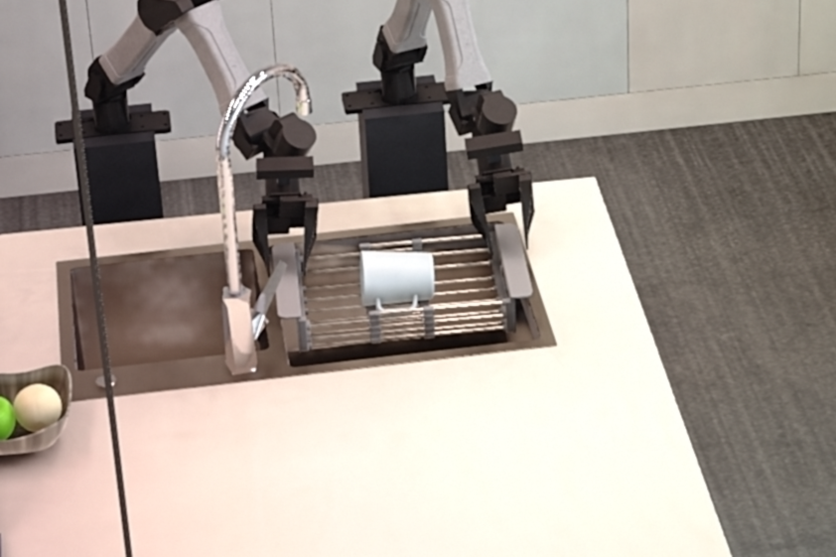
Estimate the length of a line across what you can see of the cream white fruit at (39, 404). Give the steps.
True size ≈ 6.8 cm
Endpoints: (15, 417), (58, 396)
Size in the image = √((58 - 15)² + (417 - 396)²) = 48 px
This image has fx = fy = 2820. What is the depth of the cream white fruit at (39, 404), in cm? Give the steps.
Depth = focal length × true size / size in the image = 2820 × 6.8 / 48 = 399.5 cm
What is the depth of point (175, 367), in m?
4.261
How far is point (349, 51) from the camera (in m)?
6.306
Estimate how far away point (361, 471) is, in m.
4.017
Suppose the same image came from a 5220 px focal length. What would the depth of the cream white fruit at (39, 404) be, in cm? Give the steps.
Depth = focal length × true size / size in the image = 5220 × 6.8 / 48 = 739.5 cm
